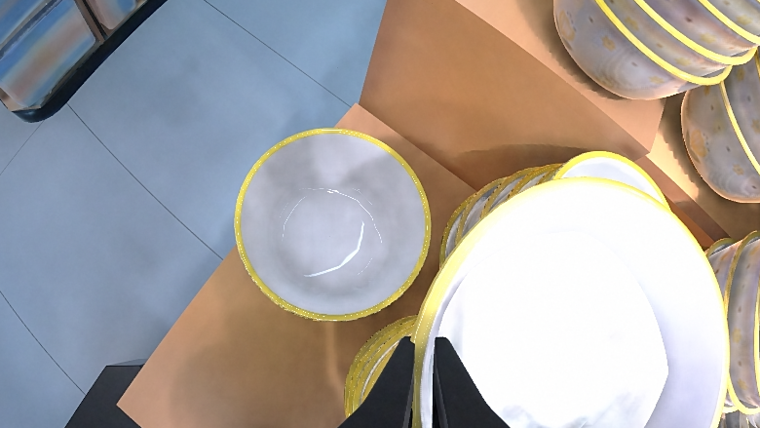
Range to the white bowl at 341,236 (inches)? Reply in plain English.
The depth at the white bowl at 341,236 is 12.0 inches.
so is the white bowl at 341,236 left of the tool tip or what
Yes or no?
yes
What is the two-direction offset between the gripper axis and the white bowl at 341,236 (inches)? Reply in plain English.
To center the white bowl at 341,236 on the tool axis, the gripper moves 2.4 inches to the left and 3.0 inches down.
